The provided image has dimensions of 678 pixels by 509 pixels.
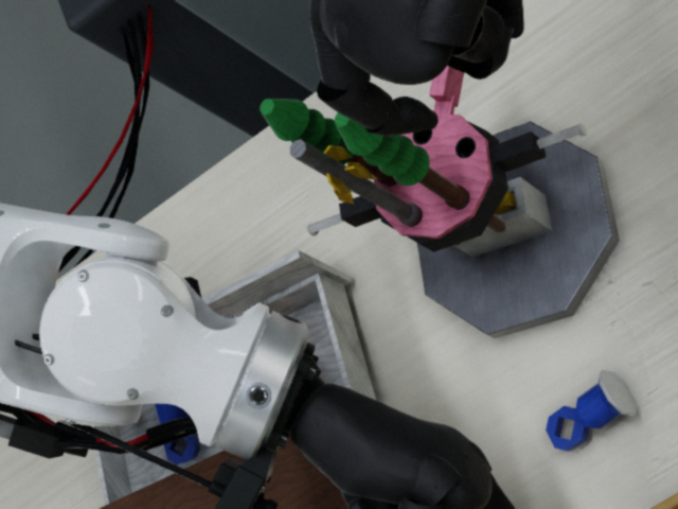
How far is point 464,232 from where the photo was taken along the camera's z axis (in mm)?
894

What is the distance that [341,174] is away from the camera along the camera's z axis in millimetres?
827

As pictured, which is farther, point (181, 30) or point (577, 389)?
point (181, 30)

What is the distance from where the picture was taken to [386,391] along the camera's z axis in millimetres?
1030

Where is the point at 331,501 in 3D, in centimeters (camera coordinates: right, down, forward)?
(-0.5, 15.2, 93.6)

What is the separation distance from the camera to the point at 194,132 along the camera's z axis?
2.16m

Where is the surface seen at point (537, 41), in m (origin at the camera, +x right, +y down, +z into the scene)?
(0.136, -0.146, 1.041)

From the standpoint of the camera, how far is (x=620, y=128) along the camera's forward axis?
3.254 ft

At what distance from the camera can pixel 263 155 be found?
113.7 centimetres

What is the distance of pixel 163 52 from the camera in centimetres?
148.6

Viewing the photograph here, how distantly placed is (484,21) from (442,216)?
0.26 m

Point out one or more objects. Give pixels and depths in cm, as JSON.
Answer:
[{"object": "dead stem", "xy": [348, 175], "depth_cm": 83.2}, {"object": "fir stem", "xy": [388, 151], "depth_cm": 80.3}, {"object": "bell", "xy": [600, 397], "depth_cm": 92.3}]

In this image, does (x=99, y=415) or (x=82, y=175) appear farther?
(x=82, y=175)

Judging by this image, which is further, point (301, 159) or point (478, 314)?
point (478, 314)

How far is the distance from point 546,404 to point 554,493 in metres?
0.06

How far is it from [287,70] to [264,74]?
0.609ft

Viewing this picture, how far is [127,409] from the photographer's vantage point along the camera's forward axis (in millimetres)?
810

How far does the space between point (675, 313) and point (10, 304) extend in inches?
15.92
